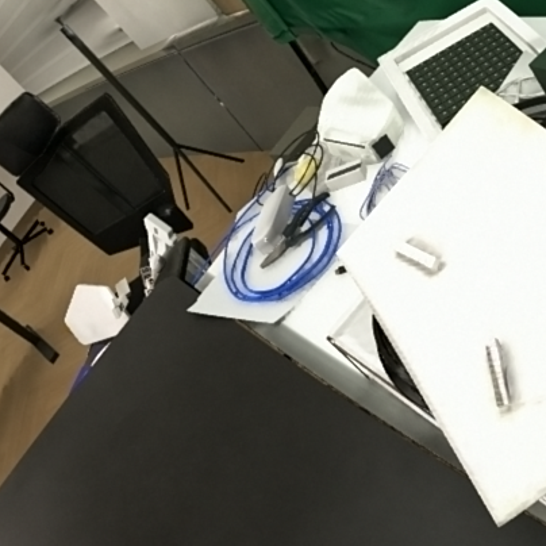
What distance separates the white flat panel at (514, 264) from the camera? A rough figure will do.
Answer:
0.35 meters, roughly.
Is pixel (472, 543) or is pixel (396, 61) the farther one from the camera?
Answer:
Pixel (396, 61) is farther.
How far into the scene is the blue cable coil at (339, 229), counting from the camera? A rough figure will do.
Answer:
It's 0.81 meters away.
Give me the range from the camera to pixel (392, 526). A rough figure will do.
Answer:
I'd say 0.47 meters.
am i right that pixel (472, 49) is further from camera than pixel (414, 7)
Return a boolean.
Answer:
False
